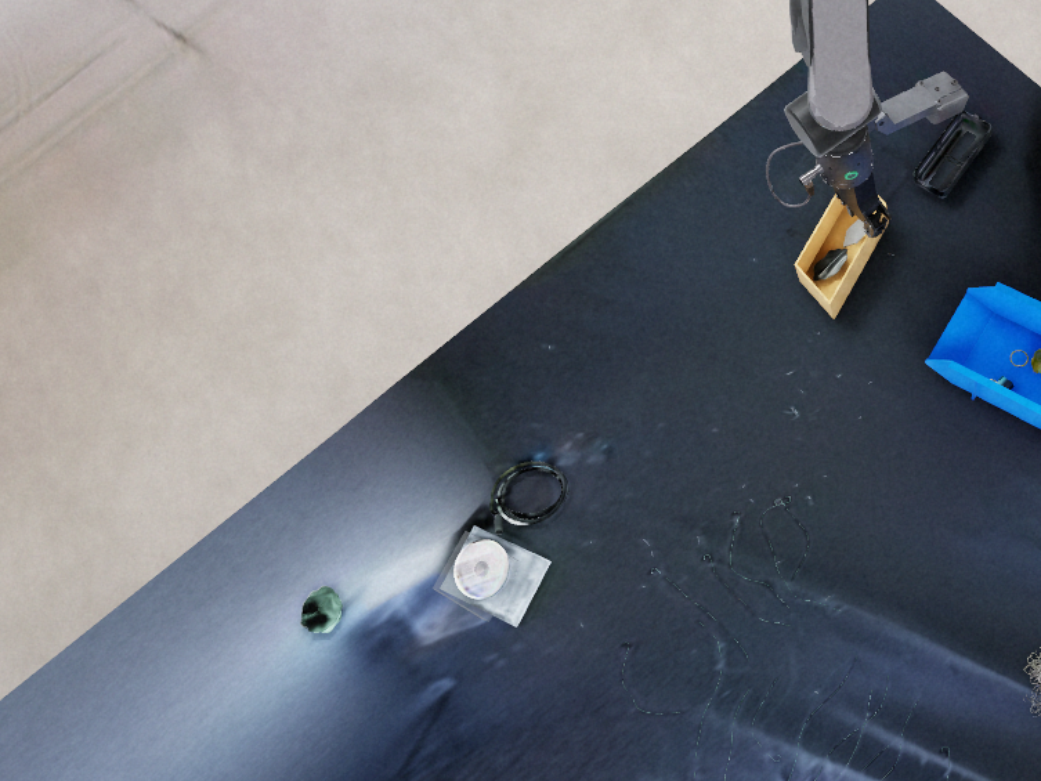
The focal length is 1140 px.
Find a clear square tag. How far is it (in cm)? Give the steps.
Pixel: (474, 561)
Edges: (450, 555), (532, 598)
Size in pixels = √((532 - 450)² + (598 - 555)²) = 93 px
Physical size ≈ 11.0 cm
Depth = focal length × physical size / size in pixels = 1140 × 11.0 / 93 = 134.8 cm
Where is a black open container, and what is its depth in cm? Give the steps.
Pixel: (964, 145)
Edges: (926, 189), (980, 116)
Size in pixels = √((980 - 926)² + (189 - 116)²) = 91 px
Physical size ≈ 11.6 cm
Depth = focal length × physical size / size in pixels = 1140 × 11.6 / 91 = 145.3 cm
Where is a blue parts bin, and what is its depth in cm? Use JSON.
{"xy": [1016, 317], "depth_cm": 128.8}
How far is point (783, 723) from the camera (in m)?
1.206
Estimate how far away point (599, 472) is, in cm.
135.9
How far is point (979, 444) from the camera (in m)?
1.268
